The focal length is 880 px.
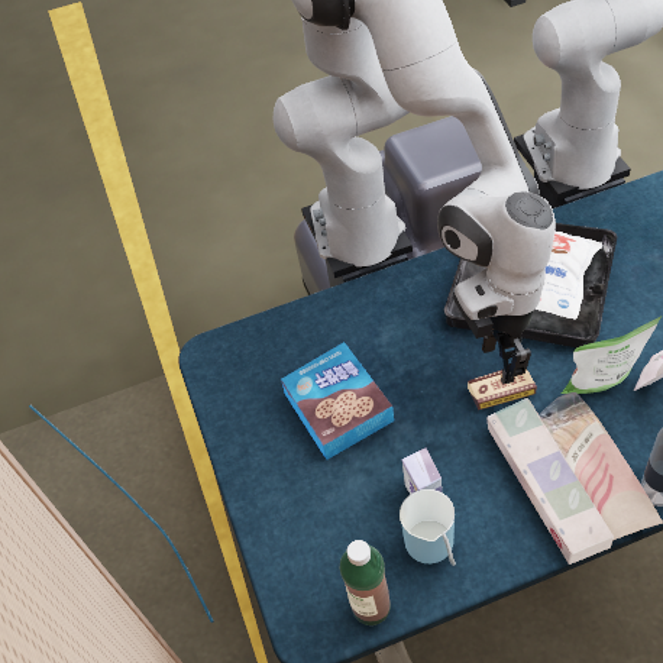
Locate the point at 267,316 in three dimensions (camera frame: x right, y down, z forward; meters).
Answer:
(-0.126, -0.029, 1.732)

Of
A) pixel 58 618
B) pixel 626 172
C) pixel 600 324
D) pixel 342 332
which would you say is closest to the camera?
pixel 58 618

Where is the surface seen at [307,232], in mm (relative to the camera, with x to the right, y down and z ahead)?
(-63, -262, 2350)

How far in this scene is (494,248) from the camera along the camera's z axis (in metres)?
1.275

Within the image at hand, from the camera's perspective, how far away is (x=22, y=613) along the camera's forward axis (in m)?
0.787

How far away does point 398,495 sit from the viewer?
1449 mm

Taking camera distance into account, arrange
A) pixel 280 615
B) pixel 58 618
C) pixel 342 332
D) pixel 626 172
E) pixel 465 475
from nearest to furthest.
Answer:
1. pixel 58 618
2. pixel 280 615
3. pixel 465 475
4. pixel 342 332
5. pixel 626 172

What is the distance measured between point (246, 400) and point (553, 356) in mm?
568

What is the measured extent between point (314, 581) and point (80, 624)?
0.452m

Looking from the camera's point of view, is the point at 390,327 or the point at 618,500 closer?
the point at 618,500

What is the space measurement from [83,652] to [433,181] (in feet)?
4.080

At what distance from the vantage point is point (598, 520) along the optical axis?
4.369 ft

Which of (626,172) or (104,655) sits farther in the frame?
(626,172)

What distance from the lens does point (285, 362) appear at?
65.13 inches

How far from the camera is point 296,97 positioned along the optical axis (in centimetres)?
150.2

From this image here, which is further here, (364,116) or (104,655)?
(364,116)

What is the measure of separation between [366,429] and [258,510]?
0.231 metres

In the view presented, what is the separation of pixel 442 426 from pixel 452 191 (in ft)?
1.967

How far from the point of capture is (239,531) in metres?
1.444

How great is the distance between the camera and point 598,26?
5.118 feet

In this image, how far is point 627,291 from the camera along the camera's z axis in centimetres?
166.1

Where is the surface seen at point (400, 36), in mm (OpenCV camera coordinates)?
(91, -386, 1171)

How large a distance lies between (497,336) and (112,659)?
2.452ft
